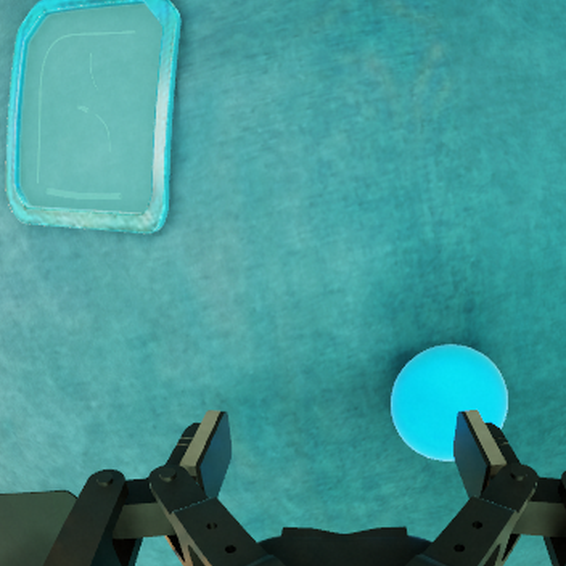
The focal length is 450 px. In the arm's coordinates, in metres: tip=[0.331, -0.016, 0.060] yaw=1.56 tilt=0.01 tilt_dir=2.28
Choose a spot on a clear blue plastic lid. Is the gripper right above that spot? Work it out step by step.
Clear blue plastic lid: at (116, 102)
Where the gripper would land: (340, 344)
Offset right in the image ≈ -0.125 m
Offset up in the image ≈ 0.139 m
Image right, in the arm's axes = (cos(yaw), sin(yaw)) = (cos(1.56), sin(1.56)) = (0.011, 1.000)
Image up, in the arm's axes = (-sin(yaw), cos(yaw)) = (-1.000, 0.011)
Move = offset right × image right + offset up × image up = -0.125 × (0.011, 1.000) + 0.139 × (-1.000, 0.011) = (-0.140, -0.123) m
Target = tip + move = (0.331, -0.016) + (-0.140, -0.123) = (0.191, -0.139) m
Length of the move = √((-0.140)² + (-0.123)²) = 0.186 m
Lined up (within 0.02 m)? 0.186 ≥ 0.02, so no
